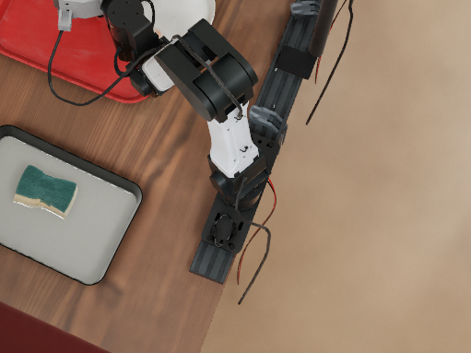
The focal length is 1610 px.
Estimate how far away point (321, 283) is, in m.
3.430
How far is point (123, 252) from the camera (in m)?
2.627
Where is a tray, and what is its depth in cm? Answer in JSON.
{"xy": [113, 207], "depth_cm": 264.2}
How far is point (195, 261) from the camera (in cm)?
261.7
